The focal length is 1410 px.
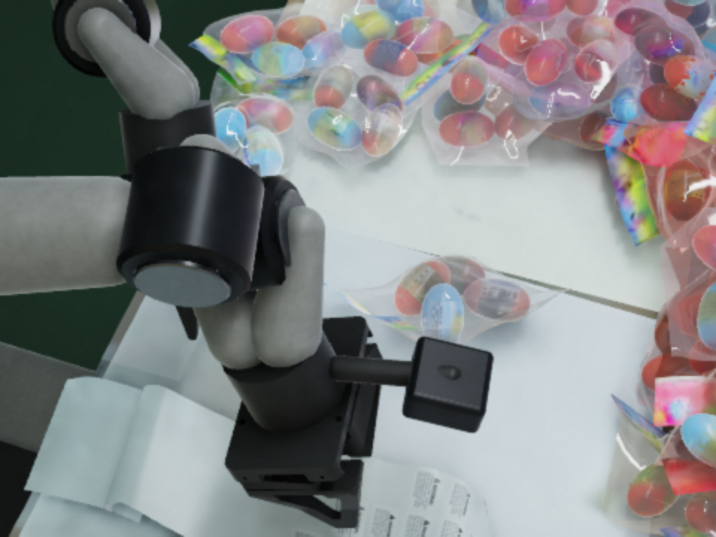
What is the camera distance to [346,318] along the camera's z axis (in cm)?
80.3

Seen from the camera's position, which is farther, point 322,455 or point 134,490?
point 134,490

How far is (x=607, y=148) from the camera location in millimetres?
1052

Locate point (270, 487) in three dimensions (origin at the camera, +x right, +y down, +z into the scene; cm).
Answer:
(-4.8, 12.0, 77.2)

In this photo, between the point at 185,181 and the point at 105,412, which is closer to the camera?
the point at 185,181

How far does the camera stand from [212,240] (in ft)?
2.094

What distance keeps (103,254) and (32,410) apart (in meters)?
0.944

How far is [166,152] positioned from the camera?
0.657 m

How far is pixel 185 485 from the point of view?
2.896ft

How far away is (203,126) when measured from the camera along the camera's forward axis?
842 millimetres

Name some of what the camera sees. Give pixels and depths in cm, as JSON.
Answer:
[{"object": "toy egg packet", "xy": [670, 169], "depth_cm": 98.6}]

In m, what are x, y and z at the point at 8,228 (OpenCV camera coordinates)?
(-0.167, -0.019, 0.669)

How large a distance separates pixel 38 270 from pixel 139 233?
0.064 metres

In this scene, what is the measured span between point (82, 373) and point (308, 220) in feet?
3.107

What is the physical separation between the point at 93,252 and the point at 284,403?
5.56 inches

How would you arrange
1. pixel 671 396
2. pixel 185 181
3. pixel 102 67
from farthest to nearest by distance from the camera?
pixel 671 396
pixel 102 67
pixel 185 181

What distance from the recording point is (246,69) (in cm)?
107.9

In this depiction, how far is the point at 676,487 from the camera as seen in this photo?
844 mm
